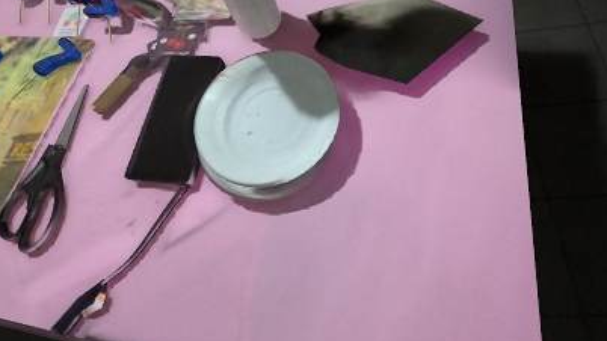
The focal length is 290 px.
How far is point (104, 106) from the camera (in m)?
0.370
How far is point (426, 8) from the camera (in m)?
0.331
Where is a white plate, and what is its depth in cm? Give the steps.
Position in the image: (260, 121)
Edge pixels: (214, 172), (319, 66)
Size in the image = sqrt((319 - 214)**2 + (172 - 66)**2) = 149 px
Actual size ~ 15.7 cm
Distance = focal length * actual size / size in the image = 290 * 15.7 / 149 = 30.6 cm
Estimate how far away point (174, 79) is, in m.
0.367
